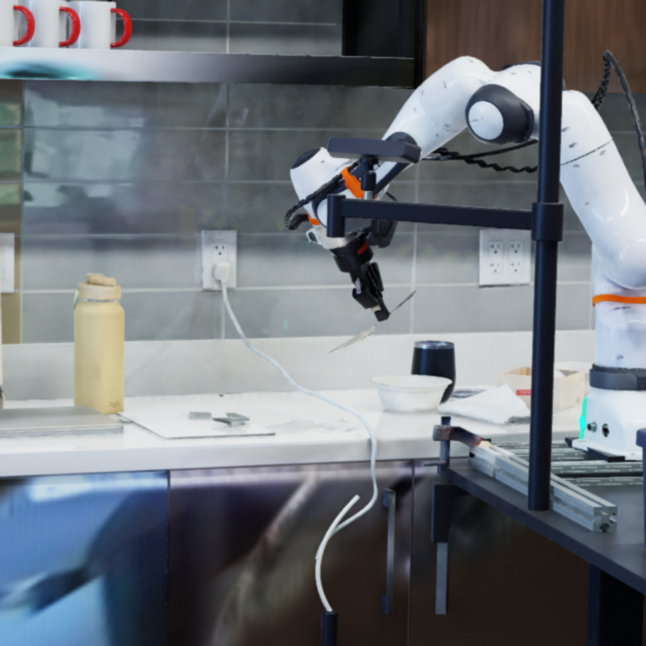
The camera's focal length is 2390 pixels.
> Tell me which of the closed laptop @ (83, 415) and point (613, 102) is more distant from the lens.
point (613, 102)
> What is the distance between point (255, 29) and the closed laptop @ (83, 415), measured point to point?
0.89 m
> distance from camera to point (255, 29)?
4.65 m
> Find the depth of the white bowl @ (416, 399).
4.46 m
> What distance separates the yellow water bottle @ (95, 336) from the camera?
4.37 m
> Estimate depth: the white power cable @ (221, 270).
4.65 m
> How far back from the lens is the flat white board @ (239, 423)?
4.23 m
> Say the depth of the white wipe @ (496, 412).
4.38 m
